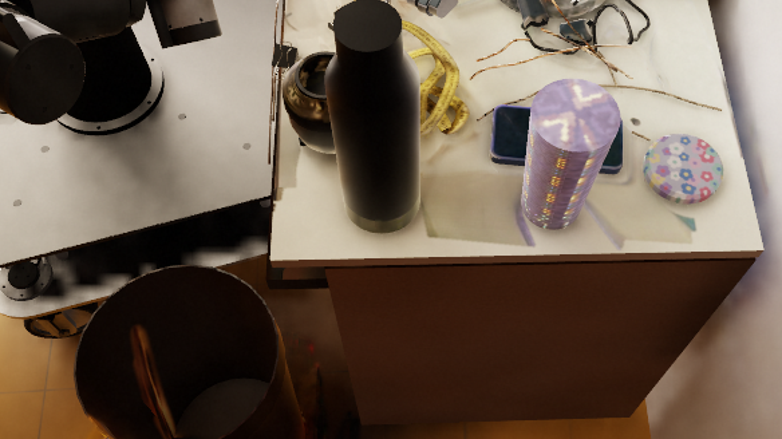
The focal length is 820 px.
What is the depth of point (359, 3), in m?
0.715
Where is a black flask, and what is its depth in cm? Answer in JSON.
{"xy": [363, 42], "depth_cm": 69.7}
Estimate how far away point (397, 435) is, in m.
1.541
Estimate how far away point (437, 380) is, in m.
1.332
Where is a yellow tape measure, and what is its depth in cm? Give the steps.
Position in the image: (439, 118)
Endpoints: (430, 35), (447, 135)
Apparent size = sqrt((447 - 430)^2 + (135 - 35)^2) = 101 px
Real size ≈ 13.0 cm
Distance from the camera = focal length * real size / apparent size = 820 * 13.0 / 101 = 105.5 cm
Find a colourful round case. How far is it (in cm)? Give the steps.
Position in the image: (691, 180)
Endpoints: (648, 151), (718, 186)
Apparent size = sqrt((718 - 648)^2 + (186 - 151)^2) = 78 px
Real size ≈ 9.2 cm
Distance from the camera = focal length * real size / apparent size = 820 * 9.2 / 78 = 96.7 cm
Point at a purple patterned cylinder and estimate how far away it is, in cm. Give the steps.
Position in the image: (588, 134)
Endpoints: (527, 137), (599, 170)
Apparent size = sqrt((599 - 527)^2 + (170 - 137)^2) = 79 px
Real size ≈ 8.3 cm
Distance from the camera = focal length * real size / apparent size = 820 * 8.3 / 79 = 86.2 cm
